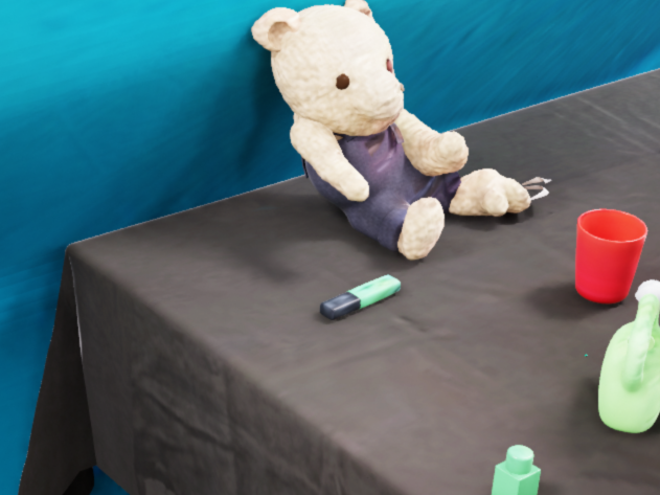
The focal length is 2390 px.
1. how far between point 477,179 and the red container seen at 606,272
about 0.24 metres
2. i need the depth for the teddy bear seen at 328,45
about 2.62 metres
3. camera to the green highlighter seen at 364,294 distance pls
about 2.57 metres
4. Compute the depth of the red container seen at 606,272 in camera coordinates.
about 2.60 metres
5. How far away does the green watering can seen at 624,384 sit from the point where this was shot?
about 2.36 metres
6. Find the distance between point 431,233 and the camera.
about 2.65 metres
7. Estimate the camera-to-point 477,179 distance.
about 2.76 metres
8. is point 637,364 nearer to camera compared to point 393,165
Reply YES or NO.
YES
